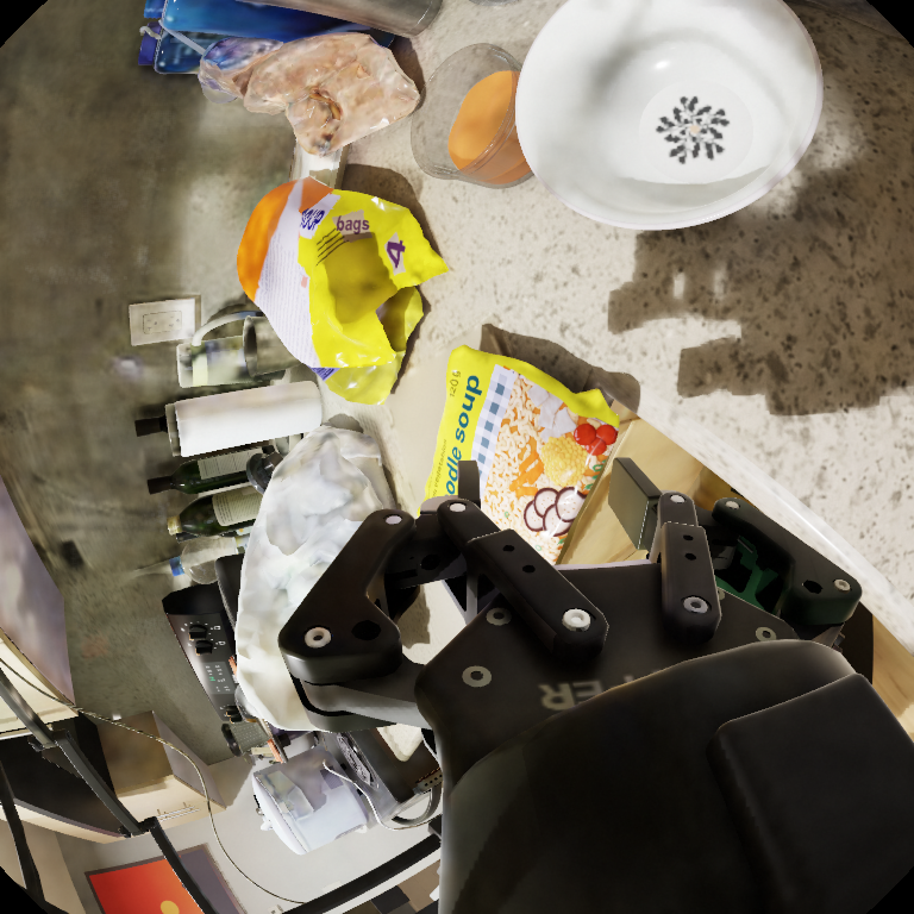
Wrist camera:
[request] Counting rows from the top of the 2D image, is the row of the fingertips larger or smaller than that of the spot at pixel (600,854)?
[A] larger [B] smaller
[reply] [B] smaller
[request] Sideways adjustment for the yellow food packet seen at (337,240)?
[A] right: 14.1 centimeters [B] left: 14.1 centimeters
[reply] [B] left: 14.1 centimeters
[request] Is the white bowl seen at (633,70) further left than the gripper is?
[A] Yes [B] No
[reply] [B] No
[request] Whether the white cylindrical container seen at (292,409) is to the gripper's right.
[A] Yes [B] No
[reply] [B] No
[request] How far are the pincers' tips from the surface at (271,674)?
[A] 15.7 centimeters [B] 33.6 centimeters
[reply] [B] 33.6 centimeters
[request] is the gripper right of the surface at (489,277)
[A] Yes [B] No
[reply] [A] Yes
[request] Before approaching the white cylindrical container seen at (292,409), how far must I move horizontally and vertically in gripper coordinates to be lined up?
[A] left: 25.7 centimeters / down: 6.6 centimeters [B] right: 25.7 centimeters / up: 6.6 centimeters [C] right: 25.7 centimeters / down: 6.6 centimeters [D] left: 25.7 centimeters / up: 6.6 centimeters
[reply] [A] left: 25.7 centimeters / down: 6.6 centimeters
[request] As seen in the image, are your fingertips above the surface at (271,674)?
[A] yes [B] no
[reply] [A] yes
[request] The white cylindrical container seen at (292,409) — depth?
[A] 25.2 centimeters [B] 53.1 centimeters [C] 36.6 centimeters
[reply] [B] 53.1 centimeters
